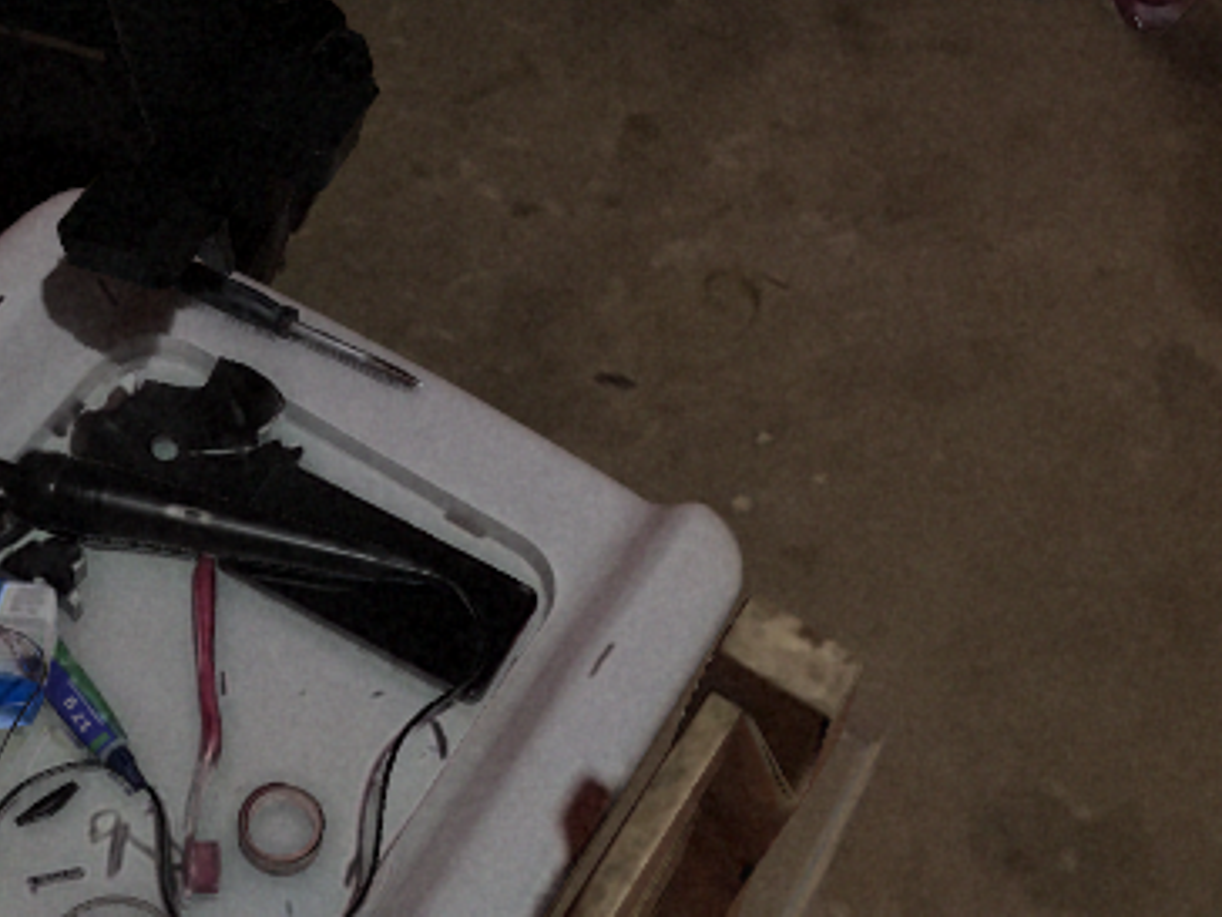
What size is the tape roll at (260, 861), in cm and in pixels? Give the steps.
True size: about 4.1 cm
Opposite edges: (282, 782), (282, 875)
Size in pixels = 875 - 782 = 93 px
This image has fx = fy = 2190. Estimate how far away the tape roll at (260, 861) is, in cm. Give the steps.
Distance from the camera = focal length * true size / size in pixels = 2190 * 4.1 / 93 = 96.5 cm
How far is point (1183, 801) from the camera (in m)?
1.549
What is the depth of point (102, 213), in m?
1.007
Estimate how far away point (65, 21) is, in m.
1.726
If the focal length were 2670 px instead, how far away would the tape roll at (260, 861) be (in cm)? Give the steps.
Distance from the camera = focal length * true size / size in pixels = 2670 * 4.1 / 93 = 117.7 cm
